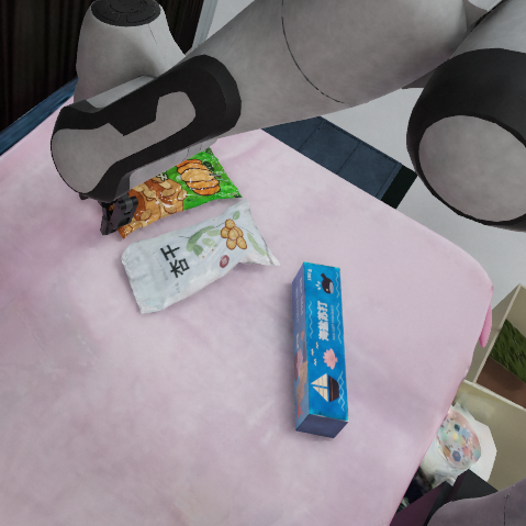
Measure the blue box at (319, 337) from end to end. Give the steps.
Actual size ≈ 21.5 cm
Opposite edges: (318, 263), (322, 435)
Size in the image = √((322 - 318)² + (435 - 263)²) = 172 px
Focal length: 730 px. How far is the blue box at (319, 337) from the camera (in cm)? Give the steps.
Depth = focal length · actual size / size in the image = 730 · 21.5 / 172 = 91.2 cm
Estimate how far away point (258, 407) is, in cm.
87.0
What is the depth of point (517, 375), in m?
1.561
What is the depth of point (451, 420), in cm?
139.4
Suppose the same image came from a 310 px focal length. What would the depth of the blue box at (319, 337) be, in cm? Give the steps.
Depth = focal length · actual size / size in the image = 310 · 21.5 / 172 = 38.8 cm
